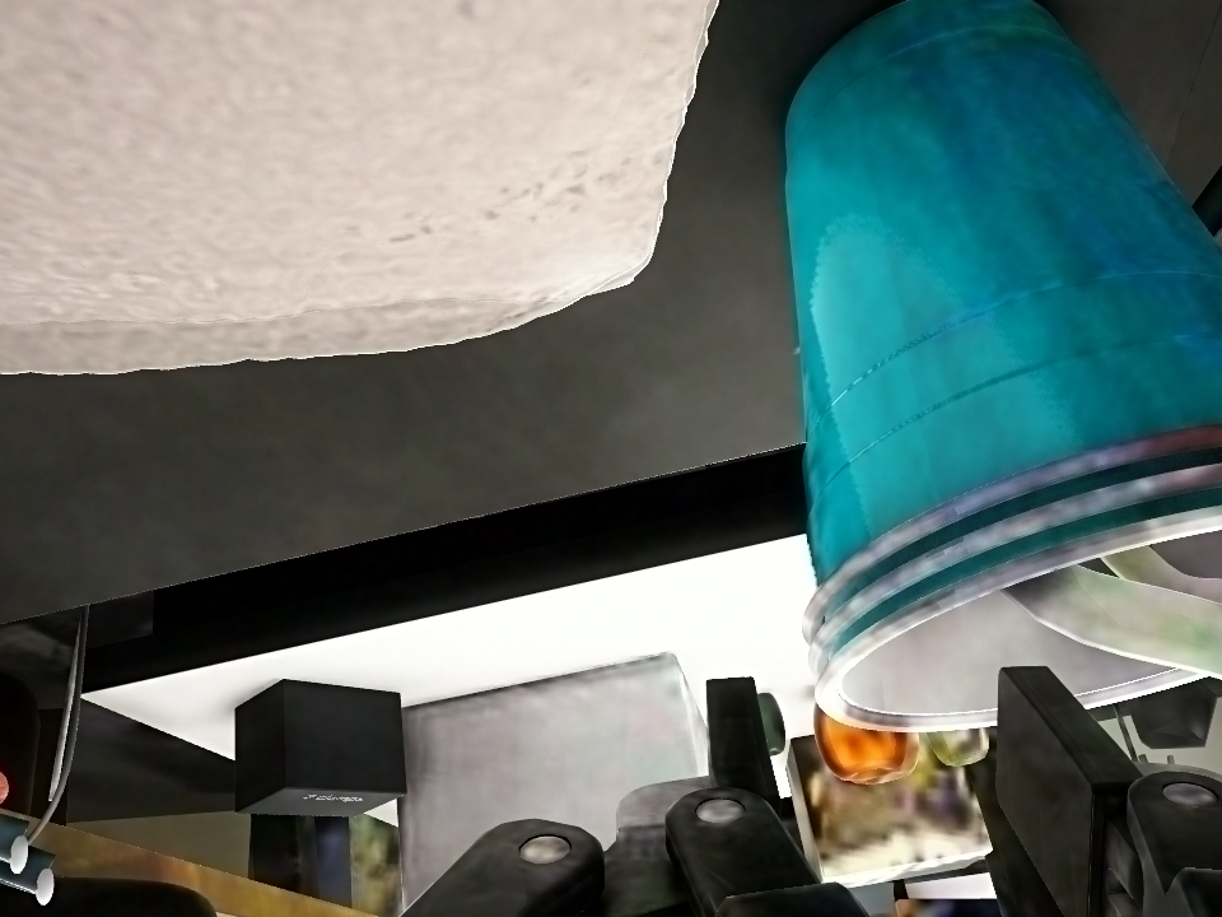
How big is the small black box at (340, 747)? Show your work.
Real size ≈ 11.2 cm
Edges: (234, 747), (403, 747)
Apparent size = 403 − 234 = 169 px
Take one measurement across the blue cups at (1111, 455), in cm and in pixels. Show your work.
Real size ≈ 11.3 cm
Edges: (1111, 93), (1111, 702)
Apparent size = 702 − 93 = 609 px
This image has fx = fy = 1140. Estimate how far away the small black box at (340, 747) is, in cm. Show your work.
Distance = focal length × real size / apparent size = 1140 × 11.2 / 169 = 75.6 cm
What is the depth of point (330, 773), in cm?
74.3
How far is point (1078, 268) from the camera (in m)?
0.17
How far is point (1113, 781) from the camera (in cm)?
13.0
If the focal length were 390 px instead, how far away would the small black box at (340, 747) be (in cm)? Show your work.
Distance = focal length × real size / apparent size = 390 × 11.2 / 169 = 25.8 cm
